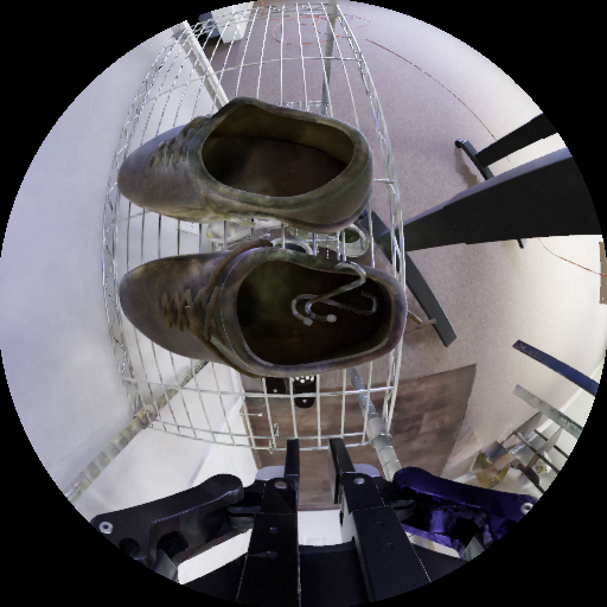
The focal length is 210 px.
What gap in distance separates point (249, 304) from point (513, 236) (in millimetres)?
357

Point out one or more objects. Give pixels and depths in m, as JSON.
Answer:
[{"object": "box", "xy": [480, 462], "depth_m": 0.867}, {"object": "brown shoe", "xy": [262, 334], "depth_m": 0.181}, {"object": "shoe rack", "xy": [376, 430], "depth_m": 0.238}, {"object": "metal hook", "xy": [308, 311], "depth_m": 0.171}]

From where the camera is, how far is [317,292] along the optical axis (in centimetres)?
17.4

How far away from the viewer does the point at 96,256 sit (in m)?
0.22

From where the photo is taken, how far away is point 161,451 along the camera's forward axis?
0.988 feet

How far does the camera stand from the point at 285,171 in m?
0.16

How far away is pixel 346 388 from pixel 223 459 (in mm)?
582

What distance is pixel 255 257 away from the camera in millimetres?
107

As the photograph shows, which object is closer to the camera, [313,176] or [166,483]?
[313,176]

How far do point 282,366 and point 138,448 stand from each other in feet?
1.28

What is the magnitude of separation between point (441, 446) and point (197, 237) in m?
1.66

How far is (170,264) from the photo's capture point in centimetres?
14.7

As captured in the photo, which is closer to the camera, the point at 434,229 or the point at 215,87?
the point at 434,229

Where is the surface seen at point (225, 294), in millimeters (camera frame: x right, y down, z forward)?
(-40, -5, 104)

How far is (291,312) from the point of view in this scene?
0.18 meters

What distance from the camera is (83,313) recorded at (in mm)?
192

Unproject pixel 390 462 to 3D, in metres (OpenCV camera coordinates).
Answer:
(0.100, 0.184, 0.180)

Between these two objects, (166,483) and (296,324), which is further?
(166,483)
